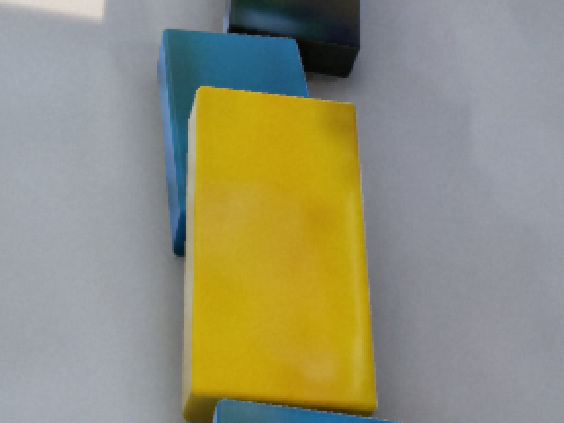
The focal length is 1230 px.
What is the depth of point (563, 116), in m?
0.200
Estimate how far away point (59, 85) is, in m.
0.190
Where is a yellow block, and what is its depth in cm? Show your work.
Pixel: (247, 167)
Edge pixels: (186, 254), (365, 254)
Size in the image = 365 − 186 = 179 px
Actual size ≈ 2.2 cm
Depth = focal length × actual size ÷ size in the image = 1230 × 2.2 ÷ 179 = 15.1 cm
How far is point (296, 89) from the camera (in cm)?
18.2
